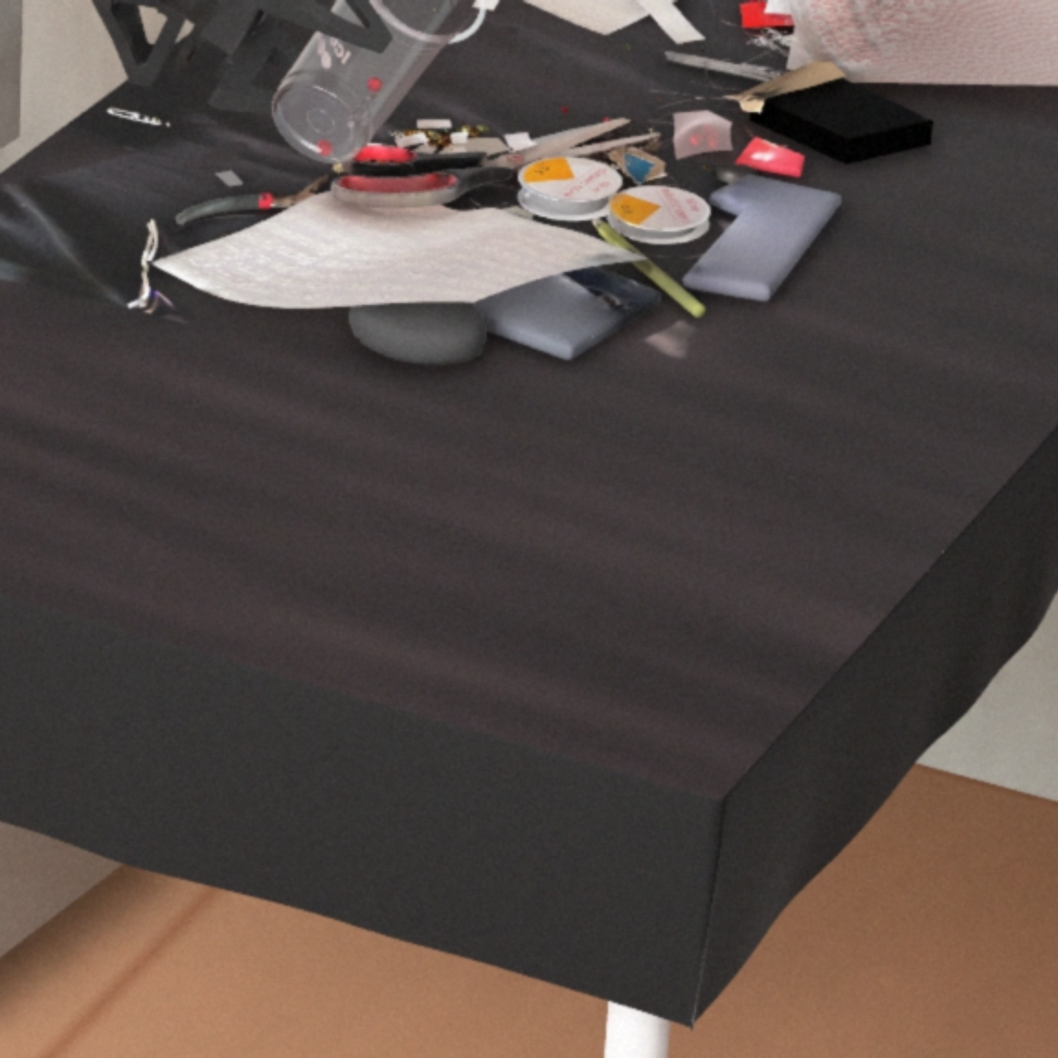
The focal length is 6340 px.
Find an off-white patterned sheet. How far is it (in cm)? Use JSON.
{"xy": [403, 254], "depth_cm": 379.9}
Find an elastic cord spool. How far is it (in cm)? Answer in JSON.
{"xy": [577, 191], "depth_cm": 391.0}
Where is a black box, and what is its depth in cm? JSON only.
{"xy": [840, 123], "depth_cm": 401.9}
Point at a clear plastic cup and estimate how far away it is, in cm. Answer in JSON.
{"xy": [366, 92], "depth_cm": 369.2}
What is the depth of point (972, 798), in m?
4.787
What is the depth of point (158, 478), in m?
3.574
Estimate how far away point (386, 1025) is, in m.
4.451
